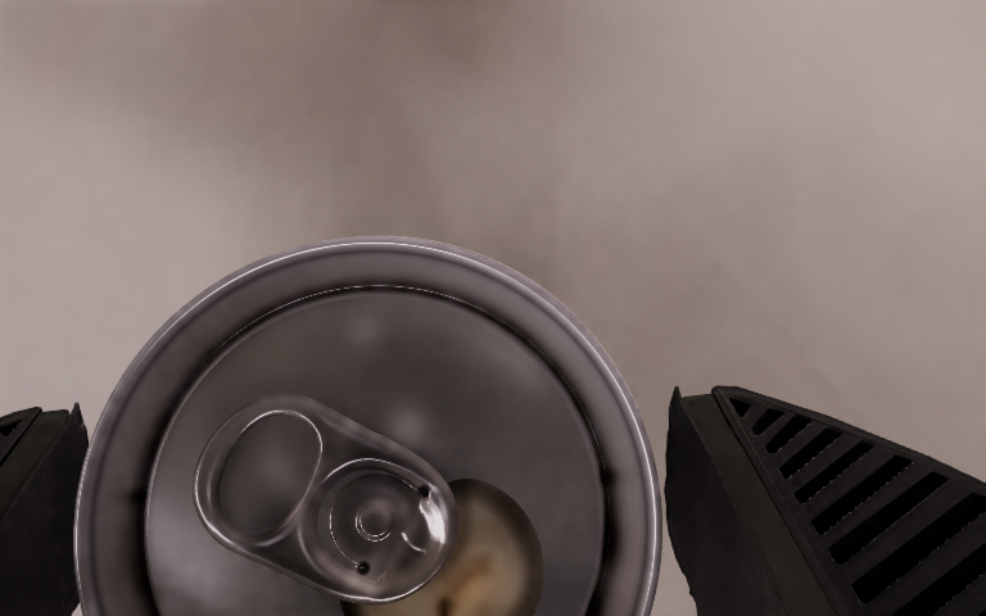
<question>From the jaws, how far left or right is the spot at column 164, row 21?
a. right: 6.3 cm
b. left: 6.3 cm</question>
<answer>b.</answer>
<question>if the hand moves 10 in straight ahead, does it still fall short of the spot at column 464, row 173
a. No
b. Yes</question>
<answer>a.</answer>
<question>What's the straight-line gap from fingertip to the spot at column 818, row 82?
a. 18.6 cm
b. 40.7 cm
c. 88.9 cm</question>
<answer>a.</answer>
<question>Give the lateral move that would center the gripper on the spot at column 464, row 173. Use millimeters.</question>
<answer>Right: 15 mm</answer>
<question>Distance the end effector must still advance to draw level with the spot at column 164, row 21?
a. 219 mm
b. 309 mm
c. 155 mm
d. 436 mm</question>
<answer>c.</answer>
